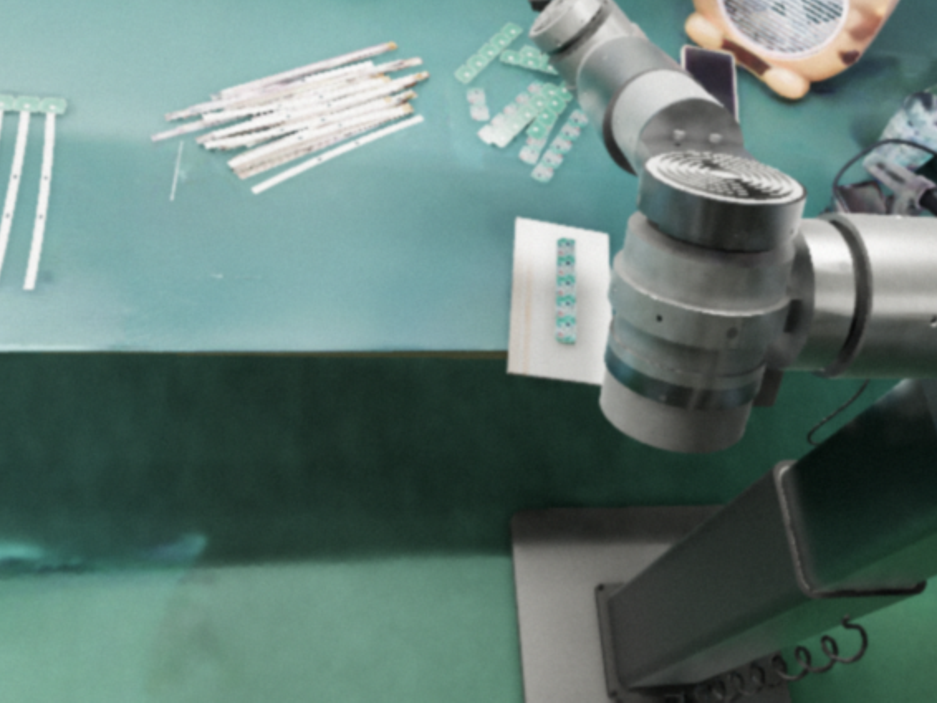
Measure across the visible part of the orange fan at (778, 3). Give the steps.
Physical size ≈ 28.8 cm
Endpoints: (693, 3), (897, 3)
Size in pixels = 897 - 693 = 204 px
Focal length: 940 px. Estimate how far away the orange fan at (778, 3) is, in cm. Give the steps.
Depth = focal length · physical size / size in pixels = 940 · 28.8 / 204 = 132.7 cm
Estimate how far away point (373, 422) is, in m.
1.823
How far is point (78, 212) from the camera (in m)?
1.092
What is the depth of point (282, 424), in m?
1.786
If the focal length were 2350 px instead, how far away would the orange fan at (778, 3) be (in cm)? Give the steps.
Depth = focal length · physical size / size in pixels = 2350 · 28.8 / 204 = 331.8 cm
